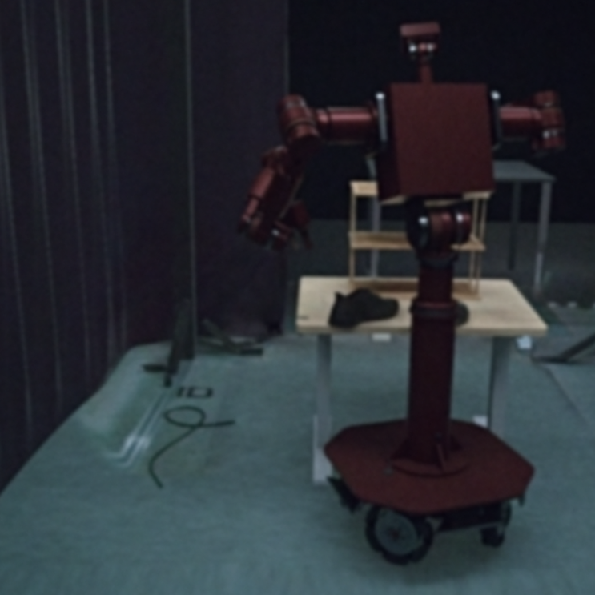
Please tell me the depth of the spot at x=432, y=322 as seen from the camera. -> 2.32m
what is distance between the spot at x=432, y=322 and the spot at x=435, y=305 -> 0.05m
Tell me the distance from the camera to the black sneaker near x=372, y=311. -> 2.67m
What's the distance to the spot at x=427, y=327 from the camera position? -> 2.33m
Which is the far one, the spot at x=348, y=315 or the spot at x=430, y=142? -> the spot at x=348, y=315
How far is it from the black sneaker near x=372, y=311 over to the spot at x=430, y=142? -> 0.65m
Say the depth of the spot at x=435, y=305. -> 2.31m
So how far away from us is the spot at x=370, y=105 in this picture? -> 2.21m
